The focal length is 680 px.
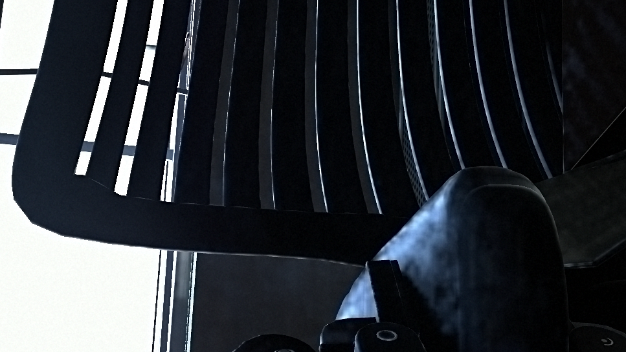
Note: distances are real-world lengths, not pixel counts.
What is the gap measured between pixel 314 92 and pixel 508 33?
0.651 ft

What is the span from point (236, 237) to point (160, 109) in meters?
0.121

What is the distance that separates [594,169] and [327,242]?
0.123 meters

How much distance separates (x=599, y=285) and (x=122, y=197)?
0.231 meters

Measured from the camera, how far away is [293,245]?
12.14 inches

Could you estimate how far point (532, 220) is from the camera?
127mm

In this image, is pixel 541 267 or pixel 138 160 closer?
pixel 541 267

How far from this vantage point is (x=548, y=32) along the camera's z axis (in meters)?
0.449

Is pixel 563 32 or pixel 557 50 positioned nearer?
pixel 563 32

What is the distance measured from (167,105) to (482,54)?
0.197 metres

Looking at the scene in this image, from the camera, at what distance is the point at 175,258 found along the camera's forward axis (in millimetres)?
1034

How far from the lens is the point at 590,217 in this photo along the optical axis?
0.681ft

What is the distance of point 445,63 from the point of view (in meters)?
0.419

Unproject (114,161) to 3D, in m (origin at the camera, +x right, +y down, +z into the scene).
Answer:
(-0.108, -0.008, 0.372)

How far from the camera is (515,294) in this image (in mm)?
122

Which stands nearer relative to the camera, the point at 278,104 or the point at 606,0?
the point at 606,0

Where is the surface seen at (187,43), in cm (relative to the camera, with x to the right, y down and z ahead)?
(-22.9, -24.3, 124.2)

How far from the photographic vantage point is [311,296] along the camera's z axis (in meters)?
0.564

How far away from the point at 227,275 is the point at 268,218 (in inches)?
9.60

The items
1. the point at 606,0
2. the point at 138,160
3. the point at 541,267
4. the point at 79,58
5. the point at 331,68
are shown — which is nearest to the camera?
the point at 541,267

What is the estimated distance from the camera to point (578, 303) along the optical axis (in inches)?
11.28

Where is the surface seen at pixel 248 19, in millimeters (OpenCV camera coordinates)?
(-41, -100, 434)

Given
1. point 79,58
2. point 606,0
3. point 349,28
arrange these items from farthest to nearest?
1. point 349,28
2. point 79,58
3. point 606,0
